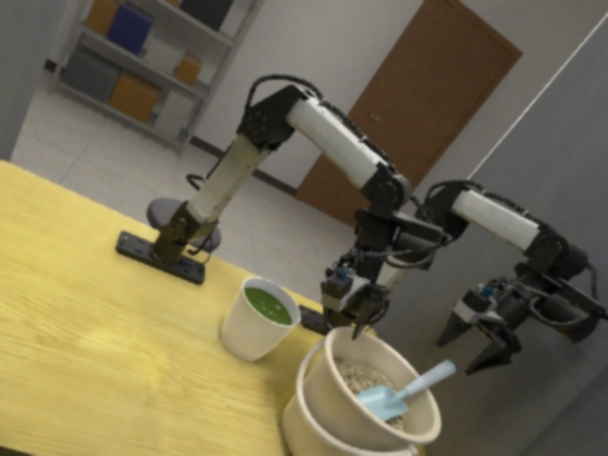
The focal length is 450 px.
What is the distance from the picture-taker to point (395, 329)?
1.231m

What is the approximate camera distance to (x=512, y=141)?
3.873 ft

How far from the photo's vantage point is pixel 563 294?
0.745 metres

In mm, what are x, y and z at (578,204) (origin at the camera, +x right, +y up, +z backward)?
(529, 46, -917)

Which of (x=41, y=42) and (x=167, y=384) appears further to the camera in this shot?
(x=41, y=42)

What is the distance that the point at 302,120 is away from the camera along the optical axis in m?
0.762

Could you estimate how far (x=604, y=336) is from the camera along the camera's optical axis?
0.753 m

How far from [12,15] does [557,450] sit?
1.099 metres

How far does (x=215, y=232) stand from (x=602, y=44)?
1354mm

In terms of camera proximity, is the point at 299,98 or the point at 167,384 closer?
the point at 167,384

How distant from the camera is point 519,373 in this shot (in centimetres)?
85.2

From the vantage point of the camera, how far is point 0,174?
0.878m

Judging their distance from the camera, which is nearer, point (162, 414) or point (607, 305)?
point (162, 414)

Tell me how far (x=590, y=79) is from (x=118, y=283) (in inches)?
43.31

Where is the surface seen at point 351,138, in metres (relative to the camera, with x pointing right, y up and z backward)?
(0.076, 0.146, -0.744)

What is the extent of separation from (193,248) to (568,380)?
2.591ft

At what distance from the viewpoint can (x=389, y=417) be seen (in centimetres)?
74.2
